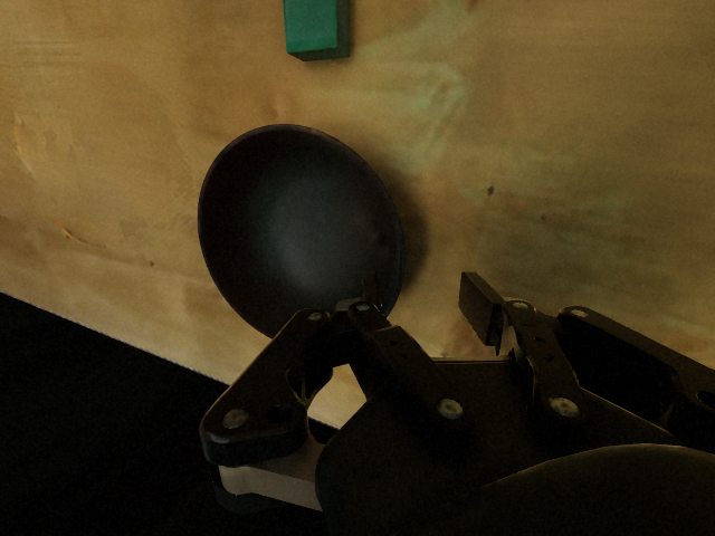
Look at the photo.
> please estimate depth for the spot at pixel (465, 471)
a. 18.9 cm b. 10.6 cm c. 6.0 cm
c
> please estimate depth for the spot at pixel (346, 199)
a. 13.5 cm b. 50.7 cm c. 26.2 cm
c
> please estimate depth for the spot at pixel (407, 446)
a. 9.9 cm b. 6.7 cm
b
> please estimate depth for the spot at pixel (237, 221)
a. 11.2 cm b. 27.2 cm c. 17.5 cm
b
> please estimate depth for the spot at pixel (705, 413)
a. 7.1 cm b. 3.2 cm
a
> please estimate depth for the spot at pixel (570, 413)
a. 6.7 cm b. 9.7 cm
a
